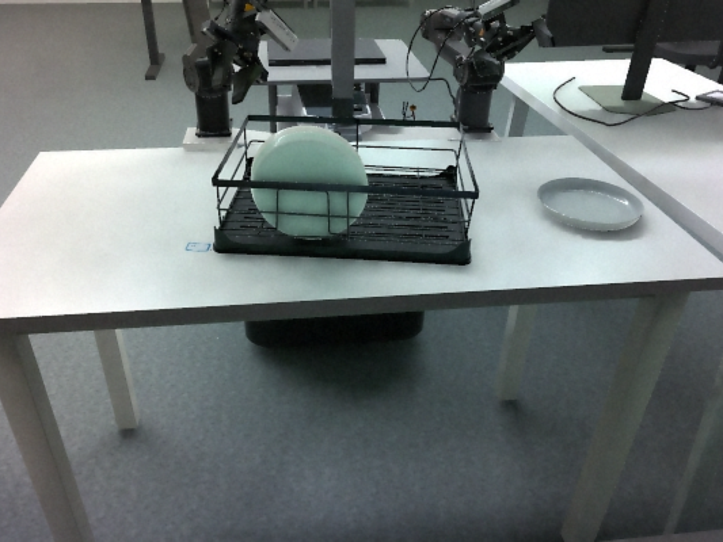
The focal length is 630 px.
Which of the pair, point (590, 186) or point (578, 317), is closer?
point (590, 186)

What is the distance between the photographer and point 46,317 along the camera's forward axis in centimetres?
85.2

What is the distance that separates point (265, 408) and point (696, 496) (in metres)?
1.048

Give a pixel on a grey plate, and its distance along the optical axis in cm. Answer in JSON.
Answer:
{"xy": [616, 213], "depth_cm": 115.4}

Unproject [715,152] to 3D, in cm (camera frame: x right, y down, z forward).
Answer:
(77.8, -26.1, 141.9)

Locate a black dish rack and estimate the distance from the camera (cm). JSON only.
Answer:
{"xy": [231, 182], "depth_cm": 93.5}

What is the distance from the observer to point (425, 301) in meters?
0.933

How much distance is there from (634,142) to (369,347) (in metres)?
0.954

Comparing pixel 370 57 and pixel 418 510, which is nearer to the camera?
pixel 418 510

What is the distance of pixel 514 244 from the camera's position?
41.56 inches

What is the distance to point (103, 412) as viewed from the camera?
1.706 metres

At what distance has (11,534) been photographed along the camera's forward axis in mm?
1388

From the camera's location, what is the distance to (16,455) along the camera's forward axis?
5.152 feet

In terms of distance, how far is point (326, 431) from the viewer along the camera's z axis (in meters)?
1.683

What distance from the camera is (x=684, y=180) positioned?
4.221 feet

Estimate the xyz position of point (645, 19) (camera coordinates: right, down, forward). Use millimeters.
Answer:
(700, -622, 1588)

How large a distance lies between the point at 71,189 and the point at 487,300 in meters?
0.800

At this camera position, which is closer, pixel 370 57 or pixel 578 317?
pixel 370 57

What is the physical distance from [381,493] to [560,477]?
1.482 feet
